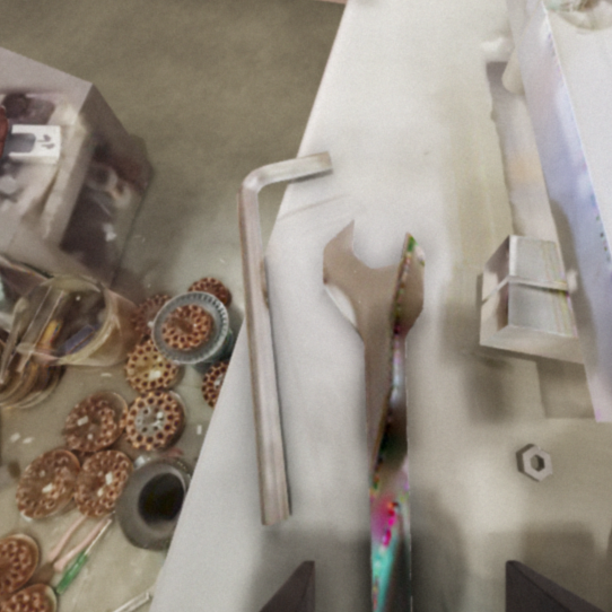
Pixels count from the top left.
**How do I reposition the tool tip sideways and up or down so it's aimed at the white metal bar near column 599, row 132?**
51 mm to the right and 112 mm up should do it.

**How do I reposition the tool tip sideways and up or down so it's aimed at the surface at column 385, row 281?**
2 mm to the left and 73 mm up should do it.

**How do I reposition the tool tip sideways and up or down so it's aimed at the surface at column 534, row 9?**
46 mm to the right and 162 mm up should do it.

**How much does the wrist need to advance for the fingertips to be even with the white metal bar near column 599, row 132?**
9 mm along the approach axis.

